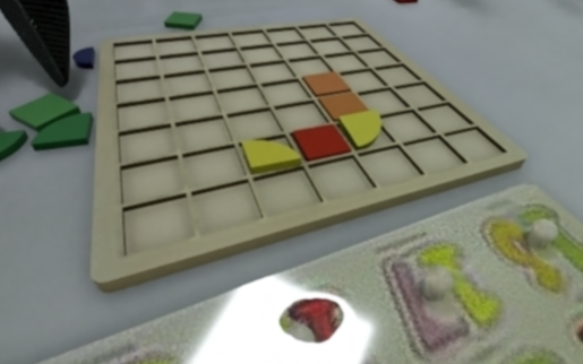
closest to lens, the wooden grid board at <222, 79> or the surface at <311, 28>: the wooden grid board at <222, 79>
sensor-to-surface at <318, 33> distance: 33.0 cm
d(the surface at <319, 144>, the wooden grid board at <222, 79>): 10.1 cm
